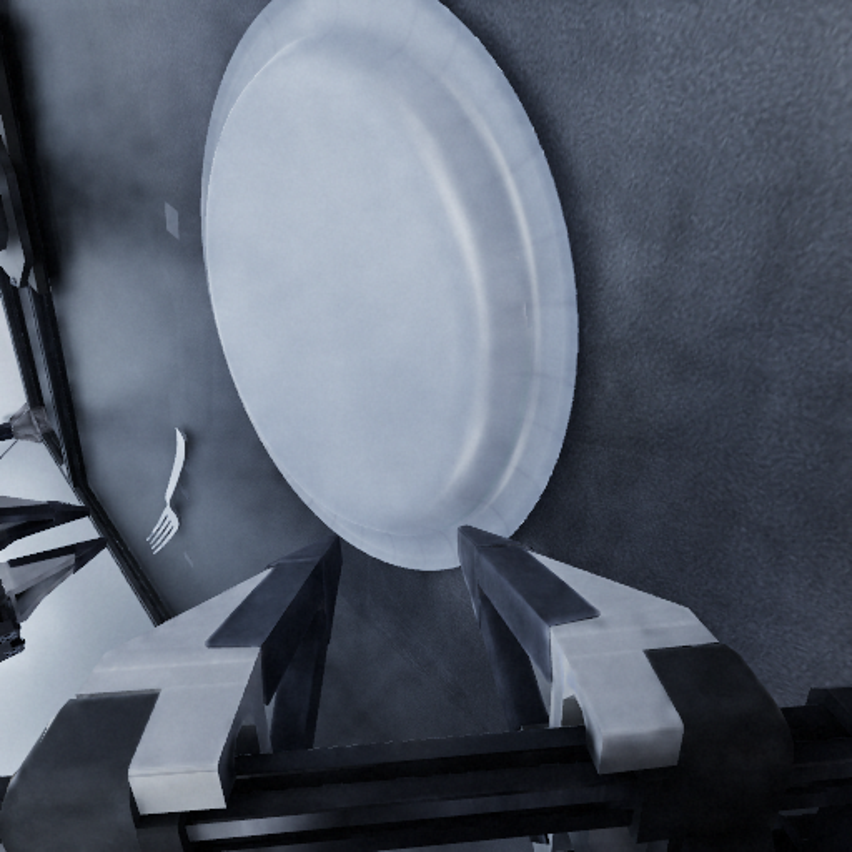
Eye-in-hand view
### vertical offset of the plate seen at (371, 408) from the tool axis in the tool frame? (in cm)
Up 0.8 cm

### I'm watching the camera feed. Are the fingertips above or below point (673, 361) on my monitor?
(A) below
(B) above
A

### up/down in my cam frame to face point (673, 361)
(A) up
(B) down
A

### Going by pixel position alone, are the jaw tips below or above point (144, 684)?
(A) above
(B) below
A

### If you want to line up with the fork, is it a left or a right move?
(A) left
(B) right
A

